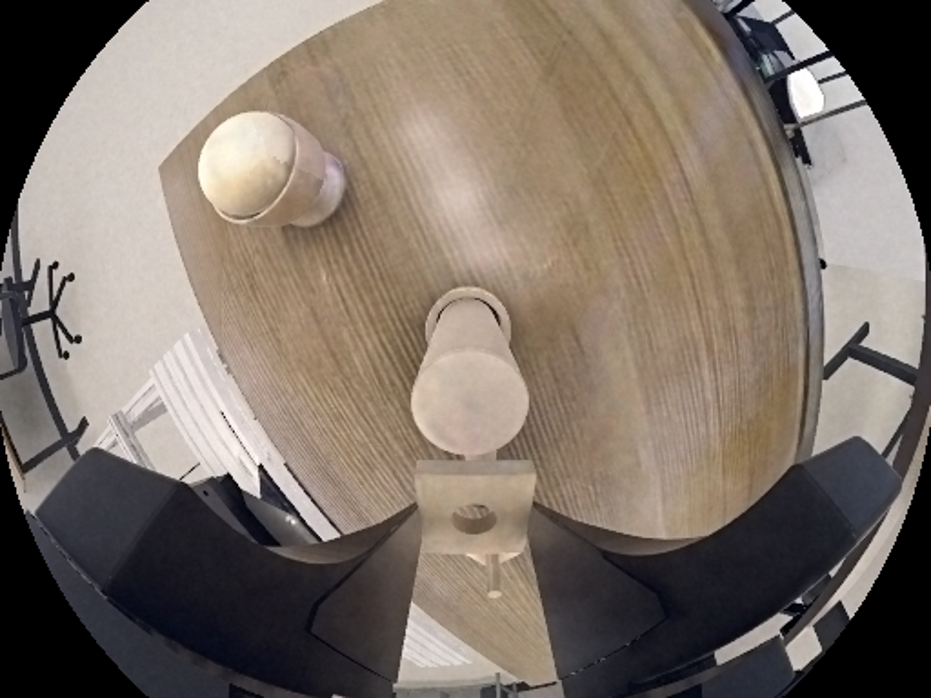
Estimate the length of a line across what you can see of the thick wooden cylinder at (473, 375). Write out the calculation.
Real span ≈ 2.7 cm
Edge pixels: (411, 405), (512, 357)
Span in pixels = √((512 - 411)² + (405 - 357)²) = 112 px
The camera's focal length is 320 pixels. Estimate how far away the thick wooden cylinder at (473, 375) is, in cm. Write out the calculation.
Distance from the camera = focal length · real span / span in pixels = 320 · 2.7 / 112 = 7.7 cm
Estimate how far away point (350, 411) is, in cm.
17.8
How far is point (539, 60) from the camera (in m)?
0.124
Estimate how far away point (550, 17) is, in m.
0.113
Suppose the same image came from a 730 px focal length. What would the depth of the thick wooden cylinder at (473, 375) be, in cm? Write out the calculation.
Distance from the camera = focal length · real span / span in pixels = 730 · 2.7 / 112 = 17.6 cm
